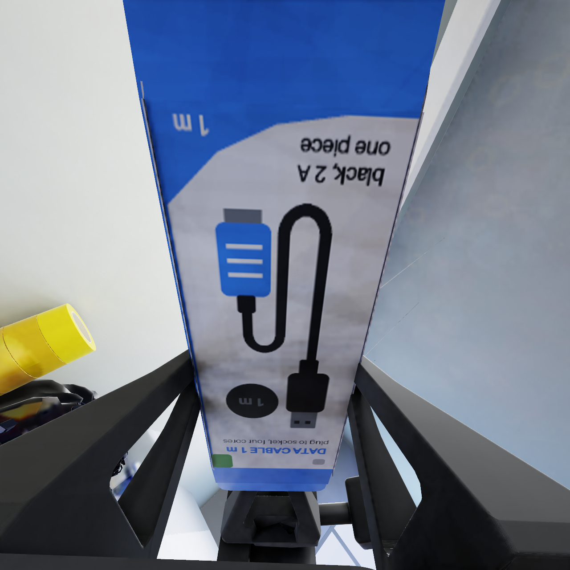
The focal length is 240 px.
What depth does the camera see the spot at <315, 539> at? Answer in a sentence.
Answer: The distance from the camera to the spot at <315, 539> comes out to 16.0 centimeters.
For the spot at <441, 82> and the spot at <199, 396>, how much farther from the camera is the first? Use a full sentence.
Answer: Relative to the camera, the spot at <441, 82> is deeper than the spot at <199, 396> by 37.8 centimeters.
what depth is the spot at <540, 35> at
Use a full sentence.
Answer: Looking through the camera, the spot at <540, 35> is about 101.7 centimeters away.
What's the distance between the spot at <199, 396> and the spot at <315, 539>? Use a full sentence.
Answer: A straight line from the spot at <199, 396> to the spot at <315, 539> would be 14.9 centimeters long.
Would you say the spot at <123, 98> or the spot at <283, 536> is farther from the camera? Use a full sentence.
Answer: Looking at the spot at <123, 98> and the spot at <283, 536>, the one further back is the spot at <123, 98>.
